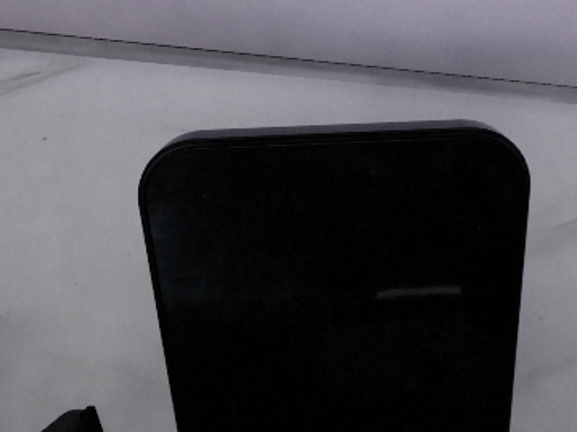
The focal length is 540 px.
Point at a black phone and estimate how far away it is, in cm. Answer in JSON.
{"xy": [298, 305], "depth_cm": 10.3}
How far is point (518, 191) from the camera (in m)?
0.096
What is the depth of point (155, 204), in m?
0.096
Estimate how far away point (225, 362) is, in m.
0.107
